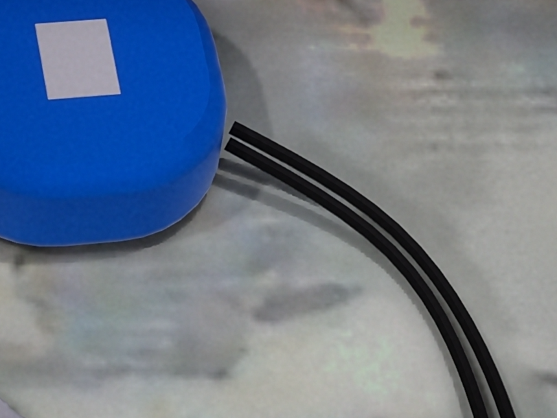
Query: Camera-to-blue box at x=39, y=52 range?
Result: ~63.4 cm
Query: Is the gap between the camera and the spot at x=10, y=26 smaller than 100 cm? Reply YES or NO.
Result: YES
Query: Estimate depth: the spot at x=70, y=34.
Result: ~63.8 cm
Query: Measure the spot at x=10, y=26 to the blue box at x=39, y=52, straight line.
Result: ~1.1 cm
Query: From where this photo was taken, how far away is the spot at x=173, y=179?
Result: ~62.5 cm
